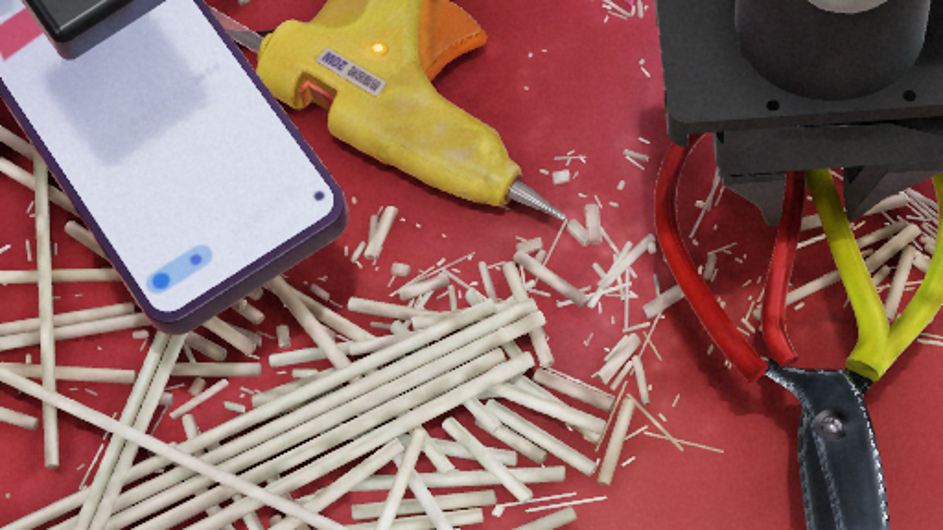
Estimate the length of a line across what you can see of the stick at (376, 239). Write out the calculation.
Actual size ≈ 2.2 cm
Endpoints: (367, 259), (393, 206)
Apparent size = √((393 − 367)² + (259 − 206)²) = 59 px
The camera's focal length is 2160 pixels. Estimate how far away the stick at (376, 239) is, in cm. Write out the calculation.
Depth = focal length × actual size / apparent size = 2160 × 2.2 / 59 = 80.5 cm
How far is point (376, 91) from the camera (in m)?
0.789
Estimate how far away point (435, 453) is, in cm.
74.8
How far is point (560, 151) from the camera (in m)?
0.803
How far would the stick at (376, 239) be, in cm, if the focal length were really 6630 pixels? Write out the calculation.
Depth = focal length × actual size / apparent size = 6630 × 2.2 / 59 = 247.2 cm
